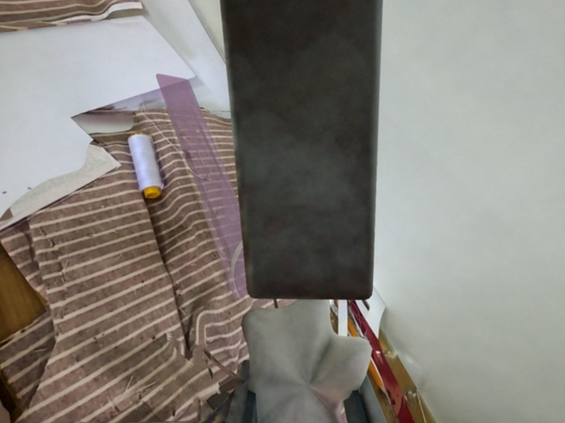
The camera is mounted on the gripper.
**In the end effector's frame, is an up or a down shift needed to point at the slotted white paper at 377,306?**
down

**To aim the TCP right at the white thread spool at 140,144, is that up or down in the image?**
up

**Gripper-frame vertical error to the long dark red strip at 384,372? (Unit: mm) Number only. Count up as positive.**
-188

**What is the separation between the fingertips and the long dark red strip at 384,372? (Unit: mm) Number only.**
273

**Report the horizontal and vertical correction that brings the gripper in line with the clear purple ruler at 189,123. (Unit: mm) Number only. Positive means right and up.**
-114, 118

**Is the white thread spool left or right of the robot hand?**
left

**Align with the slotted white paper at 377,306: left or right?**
right

